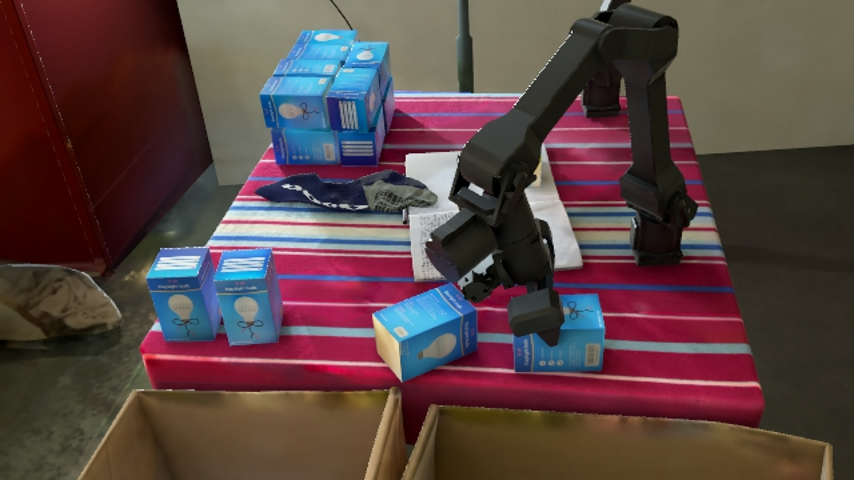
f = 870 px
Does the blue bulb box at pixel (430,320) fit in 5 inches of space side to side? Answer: Yes.
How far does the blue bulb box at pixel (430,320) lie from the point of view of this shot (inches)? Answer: 42.8 inches.
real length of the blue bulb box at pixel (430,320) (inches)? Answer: 5.6 inches.
